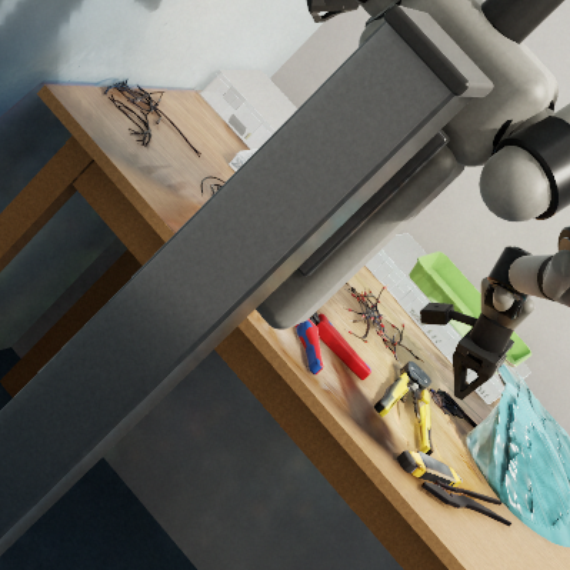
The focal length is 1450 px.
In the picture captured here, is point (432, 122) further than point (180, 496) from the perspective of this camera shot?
No

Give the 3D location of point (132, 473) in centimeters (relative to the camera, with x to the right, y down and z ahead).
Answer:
(-30.7, 37.8, 292.1)

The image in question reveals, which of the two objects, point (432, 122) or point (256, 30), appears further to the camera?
point (256, 30)

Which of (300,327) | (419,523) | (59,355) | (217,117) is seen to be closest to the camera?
(59,355)

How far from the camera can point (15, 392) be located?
9.336ft

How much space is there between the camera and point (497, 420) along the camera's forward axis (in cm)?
214.8

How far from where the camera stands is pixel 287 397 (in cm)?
195.8

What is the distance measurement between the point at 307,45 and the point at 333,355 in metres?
0.86

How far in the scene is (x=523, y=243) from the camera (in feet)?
8.54

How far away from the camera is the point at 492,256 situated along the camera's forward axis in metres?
2.63

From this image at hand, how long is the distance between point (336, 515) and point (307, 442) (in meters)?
0.86

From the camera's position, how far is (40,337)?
2957mm

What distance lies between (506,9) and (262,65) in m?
1.15

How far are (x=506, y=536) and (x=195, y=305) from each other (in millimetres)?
740

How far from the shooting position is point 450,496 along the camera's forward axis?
1.95 meters

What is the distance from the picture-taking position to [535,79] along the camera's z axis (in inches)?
59.22

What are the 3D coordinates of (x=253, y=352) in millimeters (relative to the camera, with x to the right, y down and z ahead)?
(-43, 91, 1967)
